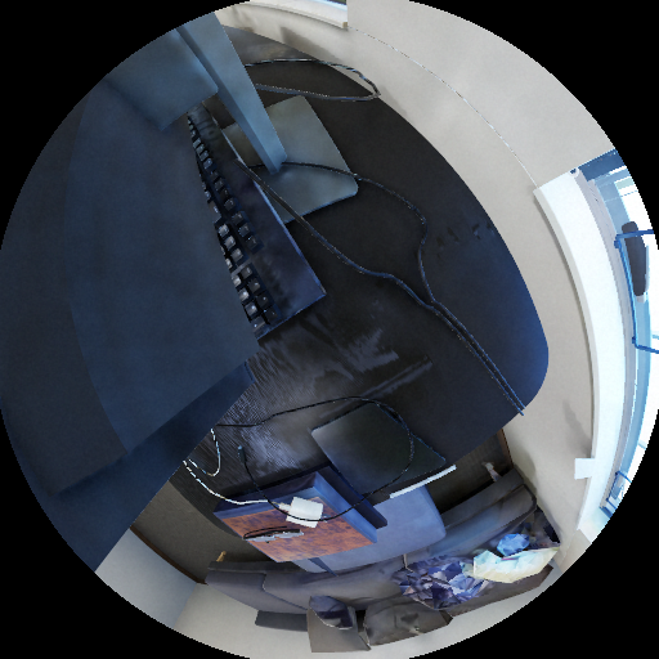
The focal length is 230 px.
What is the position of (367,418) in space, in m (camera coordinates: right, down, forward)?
(0.051, 0.120, 0.294)

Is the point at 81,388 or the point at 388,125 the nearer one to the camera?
the point at 81,388

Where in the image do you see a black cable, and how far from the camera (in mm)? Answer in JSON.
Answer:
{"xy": [240, 452], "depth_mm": 316}

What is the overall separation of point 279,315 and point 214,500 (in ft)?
1.419

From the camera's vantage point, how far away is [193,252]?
5.23 inches

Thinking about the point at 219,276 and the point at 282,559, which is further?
the point at 282,559

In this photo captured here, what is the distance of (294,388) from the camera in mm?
305

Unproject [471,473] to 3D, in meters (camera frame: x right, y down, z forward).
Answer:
(0.896, 0.904, 1.084)

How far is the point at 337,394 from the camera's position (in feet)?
0.992

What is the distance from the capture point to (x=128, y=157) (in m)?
0.069

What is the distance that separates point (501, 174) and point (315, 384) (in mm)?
451

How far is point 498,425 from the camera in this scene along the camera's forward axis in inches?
11.51

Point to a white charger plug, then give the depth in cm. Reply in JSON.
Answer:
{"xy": [306, 507], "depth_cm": 25.6}

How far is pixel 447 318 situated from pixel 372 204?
17.7 cm

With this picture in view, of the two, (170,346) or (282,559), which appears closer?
(170,346)

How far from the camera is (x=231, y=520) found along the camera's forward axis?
0.987 ft

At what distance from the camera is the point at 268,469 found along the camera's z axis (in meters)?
0.330

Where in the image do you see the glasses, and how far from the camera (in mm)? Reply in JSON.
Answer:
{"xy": [292, 532], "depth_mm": 261}

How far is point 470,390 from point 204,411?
0.329m

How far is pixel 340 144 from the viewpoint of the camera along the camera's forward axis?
0.255 m
